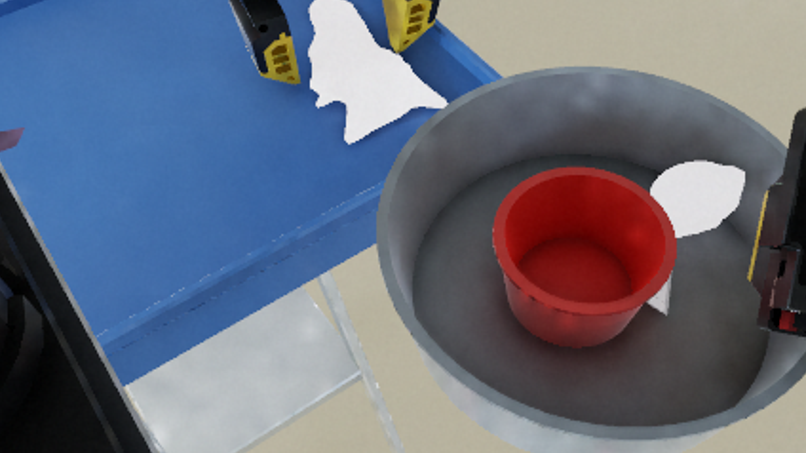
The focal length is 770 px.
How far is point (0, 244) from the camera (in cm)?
19.2
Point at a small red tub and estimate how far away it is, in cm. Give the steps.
Position in the image: (544, 227)
Opposite edges: (513, 313), (640, 186)
Span in pixels = √((640 - 513)² + (313 - 186)²) = 180 px
Physical span ≈ 7.4 cm
Distance = focal length · physical span / span in pixels = 770 · 7.4 / 180 = 31.7 cm
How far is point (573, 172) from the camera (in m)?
0.319
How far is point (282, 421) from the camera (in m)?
1.319
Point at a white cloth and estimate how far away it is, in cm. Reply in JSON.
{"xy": [383, 99], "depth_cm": 52.7}
